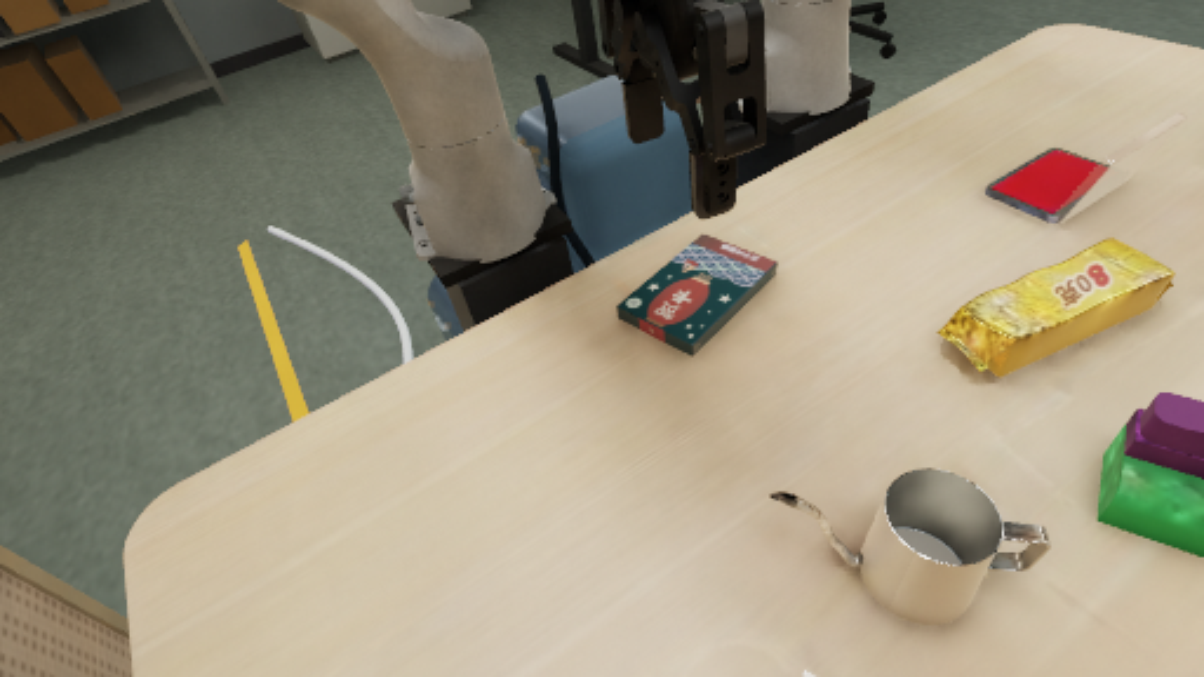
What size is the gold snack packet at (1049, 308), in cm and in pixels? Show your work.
True span ≈ 18.7 cm
Opposite edges: (959, 349), (1155, 261)
Apparent span = sqrt((1155 - 959)^2 + (349 - 261)^2) = 215 px
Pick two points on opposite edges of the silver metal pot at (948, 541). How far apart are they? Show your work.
True span ≈ 9.2 cm
Opposite edges: (860, 572), (955, 475)
Apparent span = sqrt((955 - 860)^2 + (572 - 475)^2) = 136 px
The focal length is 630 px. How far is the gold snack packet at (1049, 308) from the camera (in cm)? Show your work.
Distance = focal length * true span / apparent span = 630 * 18.7 / 215 = 54.8 cm
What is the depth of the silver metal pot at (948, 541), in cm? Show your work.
Distance = focal length * true span / apparent span = 630 * 9.2 / 136 = 42.6 cm
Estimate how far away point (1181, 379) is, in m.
0.51
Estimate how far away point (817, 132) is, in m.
0.88
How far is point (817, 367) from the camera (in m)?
0.57
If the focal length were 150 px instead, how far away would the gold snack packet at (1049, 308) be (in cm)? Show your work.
Distance = focal length * true span / apparent span = 150 * 18.7 / 215 = 13.0 cm
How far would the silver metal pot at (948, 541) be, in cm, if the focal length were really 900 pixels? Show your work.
Distance = focal length * true span / apparent span = 900 * 9.2 / 136 = 60.9 cm
